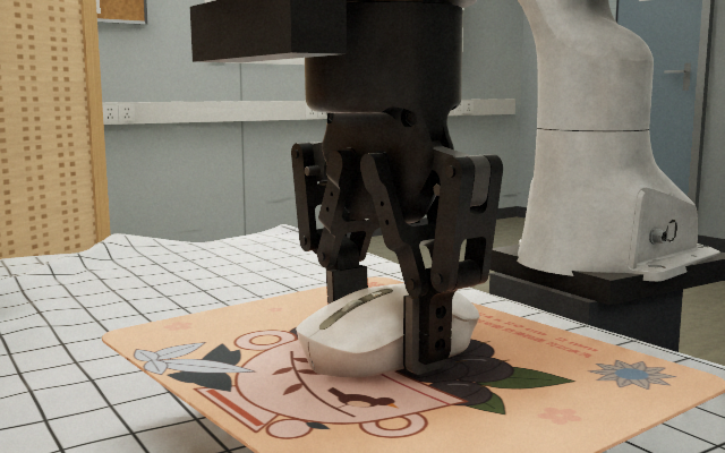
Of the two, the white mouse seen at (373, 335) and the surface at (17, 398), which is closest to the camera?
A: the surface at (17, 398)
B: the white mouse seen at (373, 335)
B: the white mouse seen at (373, 335)
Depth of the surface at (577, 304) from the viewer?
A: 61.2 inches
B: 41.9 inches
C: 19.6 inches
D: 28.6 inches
D: 28.6 inches
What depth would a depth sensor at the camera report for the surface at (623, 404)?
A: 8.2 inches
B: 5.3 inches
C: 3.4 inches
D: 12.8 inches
D: 12.8 inches
